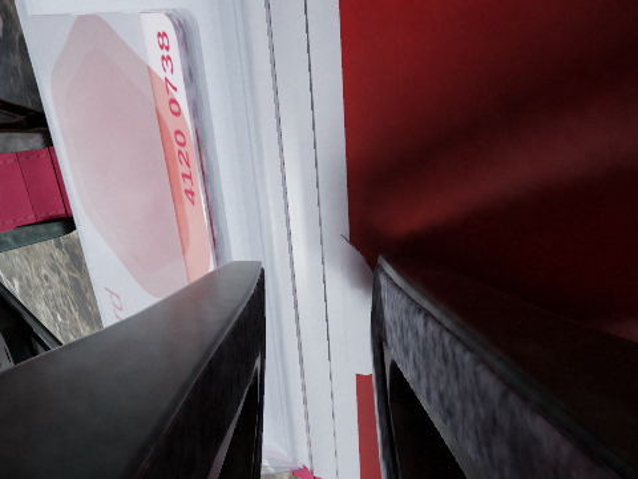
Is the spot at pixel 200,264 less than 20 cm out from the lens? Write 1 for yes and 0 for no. 1
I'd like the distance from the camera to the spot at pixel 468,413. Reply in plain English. Somewhere near 3.5 cm.
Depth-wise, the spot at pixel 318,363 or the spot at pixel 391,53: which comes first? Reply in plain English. I'd say the spot at pixel 391,53.
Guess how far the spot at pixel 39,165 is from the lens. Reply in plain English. It's 14.8 cm away.
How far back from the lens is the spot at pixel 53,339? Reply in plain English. It's roughly 27.6 cm from the lens.
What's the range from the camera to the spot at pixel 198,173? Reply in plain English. Close to 8.7 cm.
